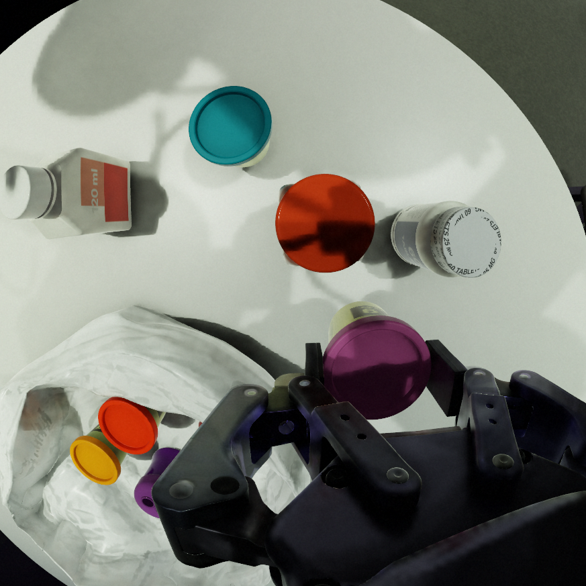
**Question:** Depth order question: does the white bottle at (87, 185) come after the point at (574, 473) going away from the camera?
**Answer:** yes

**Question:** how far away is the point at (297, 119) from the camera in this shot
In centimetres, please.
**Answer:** about 23 cm

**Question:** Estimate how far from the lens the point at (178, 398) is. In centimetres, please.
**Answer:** about 21 cm

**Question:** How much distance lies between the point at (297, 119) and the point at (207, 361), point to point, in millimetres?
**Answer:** about 183 mm

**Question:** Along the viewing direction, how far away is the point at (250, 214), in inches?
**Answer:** about 10 in

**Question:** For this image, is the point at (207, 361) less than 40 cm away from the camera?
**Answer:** yes

